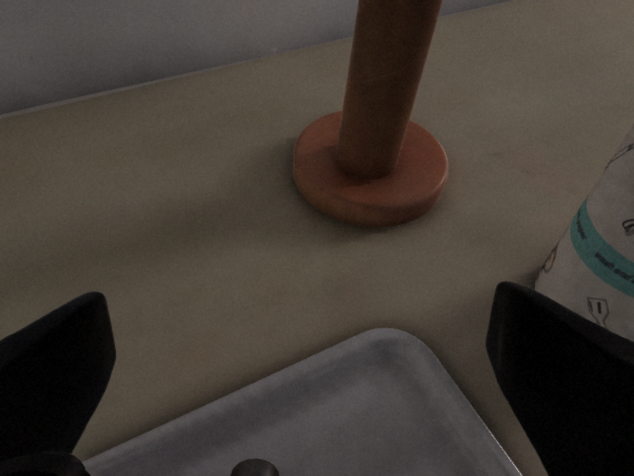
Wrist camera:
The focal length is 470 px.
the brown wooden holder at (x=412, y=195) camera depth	354 millimetres.
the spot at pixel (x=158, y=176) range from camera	384 millimetres.
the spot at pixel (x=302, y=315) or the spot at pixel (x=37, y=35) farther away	The spot at pixel (x=37, y=35).
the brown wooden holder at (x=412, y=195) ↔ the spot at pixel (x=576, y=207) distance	146 millimetres.
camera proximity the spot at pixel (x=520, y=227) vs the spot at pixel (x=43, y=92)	The spot at pixel (x=520, y=227).
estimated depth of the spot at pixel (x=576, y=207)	386 millimetres.
